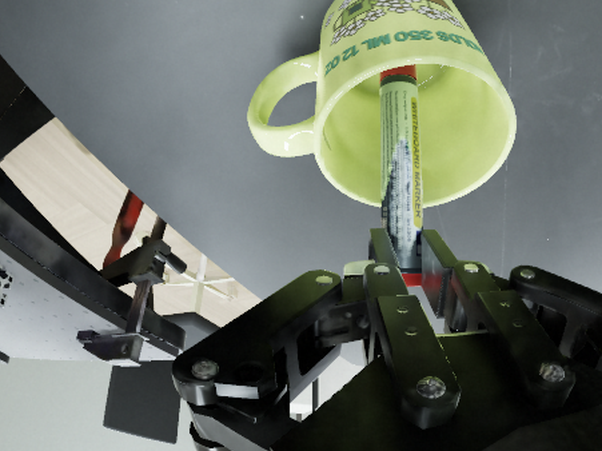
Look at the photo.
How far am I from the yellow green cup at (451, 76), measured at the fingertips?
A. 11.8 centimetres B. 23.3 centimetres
A. 11.8 centimetres

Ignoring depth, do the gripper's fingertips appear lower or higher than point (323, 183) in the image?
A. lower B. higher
A. lower

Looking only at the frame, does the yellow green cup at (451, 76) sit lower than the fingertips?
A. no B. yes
A. no

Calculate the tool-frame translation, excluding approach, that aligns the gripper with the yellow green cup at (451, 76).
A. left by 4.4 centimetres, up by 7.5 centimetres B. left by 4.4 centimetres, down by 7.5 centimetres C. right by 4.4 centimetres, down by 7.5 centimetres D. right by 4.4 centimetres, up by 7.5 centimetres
D. right by 4.4 centimetres, up by 7.5 centimetres

